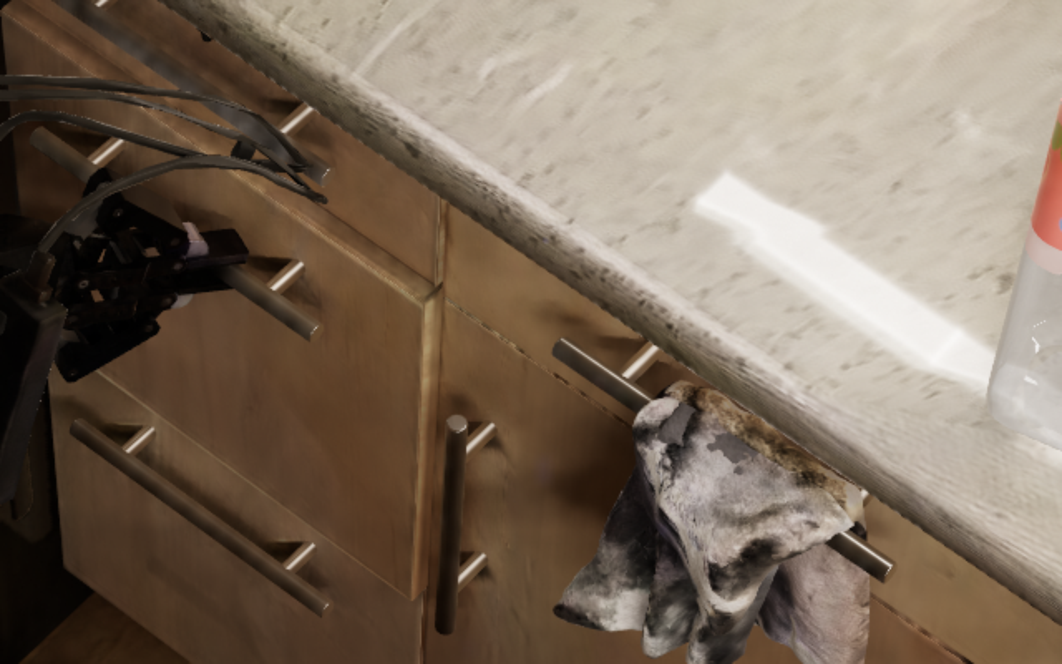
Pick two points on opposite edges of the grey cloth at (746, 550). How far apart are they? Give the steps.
Real size ≈ 13.5 cm
Edge pixels: (619, 496), (869, 604)
Apparent size = √((869 − 619)² + (604 − 496)²) = 272 px
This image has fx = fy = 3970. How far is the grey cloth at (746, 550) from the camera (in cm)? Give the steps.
Distance = focal length × real size / apparent size = 3970 × 13.5 / 272 = 197.0 cm
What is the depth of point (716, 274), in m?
1.877
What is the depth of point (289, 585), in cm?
235.0
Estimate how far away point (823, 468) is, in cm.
190.3
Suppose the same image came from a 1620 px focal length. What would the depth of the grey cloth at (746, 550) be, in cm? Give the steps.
Distance = focal length × real size / apparent size = 1620 × 13.5 / 272 = 80.4 cm
